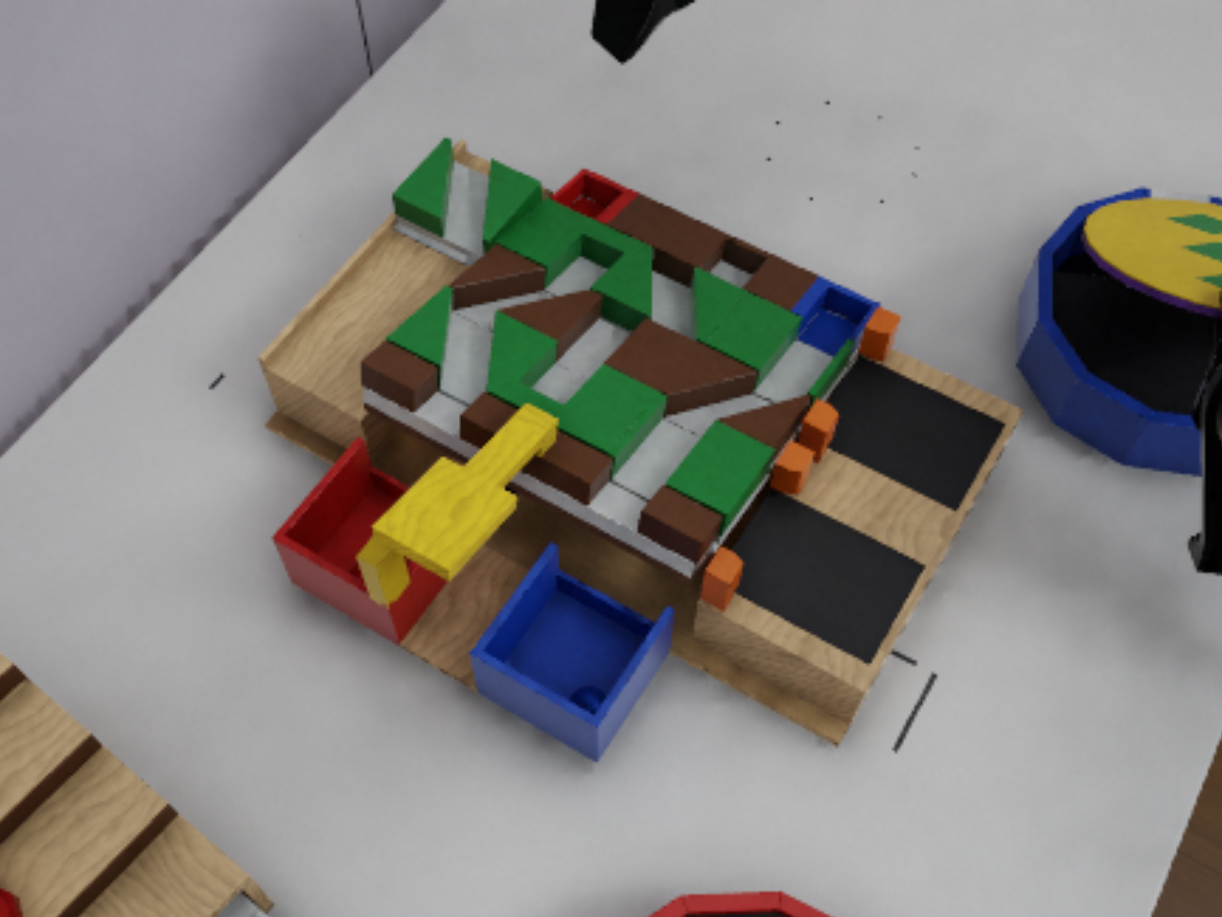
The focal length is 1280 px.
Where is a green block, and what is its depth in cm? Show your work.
Position in the image: (718, 478)
Opposite edges: (632, 423), (747, 504)
Size in the image = sqrt((747 - 632)**2 + (504 - 423)**2) = 141 px
Actual size ~ 6.1 cm
Depth = focal length * actual size / size in the image = 1280 * 6.1 / 141 = 55.4 cm
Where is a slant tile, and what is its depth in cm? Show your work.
Position in the image: (450, 190)
Opposite edges: (409, 177), (511, 228)
Size in the image = sqrt((511 - 409)**2 + (228 - 177)**2) = 114 px
Actual size ~ 5.9 cm
Depth = focal length * actual size / size in the image = 1280 * 5.9 / 114 = 66.2 cm
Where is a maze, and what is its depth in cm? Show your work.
Position in the image: (498, 565)
Opposite edges: (314, 296), (905, 626)
Size in the image = sqrt((905 - 314)**2 + (626 - 296)**2) = 677 px
Actual size ~ 32.3 cm
Depth = focal length * actual size / size in the image = 1280 * 32.3 / 677 = 61.1 cm
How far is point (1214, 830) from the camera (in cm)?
130.6
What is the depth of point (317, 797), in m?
0.552
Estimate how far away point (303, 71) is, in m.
0.741
